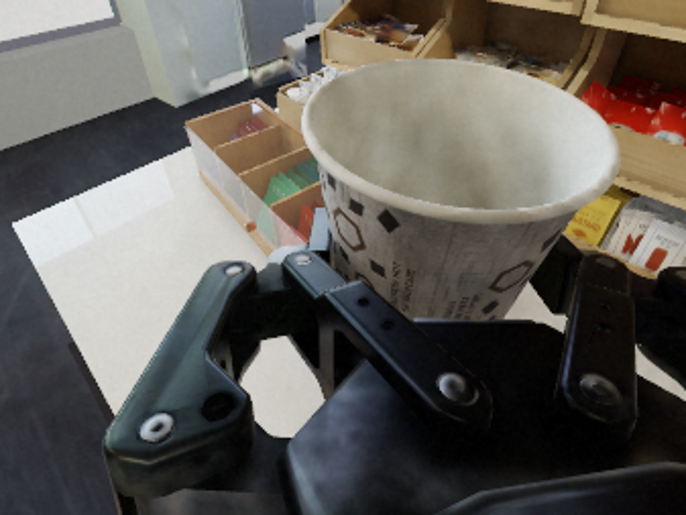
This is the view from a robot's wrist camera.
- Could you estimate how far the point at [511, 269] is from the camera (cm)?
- 11.2 centimetres
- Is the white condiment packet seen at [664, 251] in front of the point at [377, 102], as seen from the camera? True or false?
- false
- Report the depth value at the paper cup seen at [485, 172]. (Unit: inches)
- 6.4 inches
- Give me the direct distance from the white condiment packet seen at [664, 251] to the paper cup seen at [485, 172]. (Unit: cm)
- 35.2 centimetres
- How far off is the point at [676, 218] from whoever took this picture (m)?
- 0.403 metres
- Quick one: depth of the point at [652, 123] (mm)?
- 364 millimetres
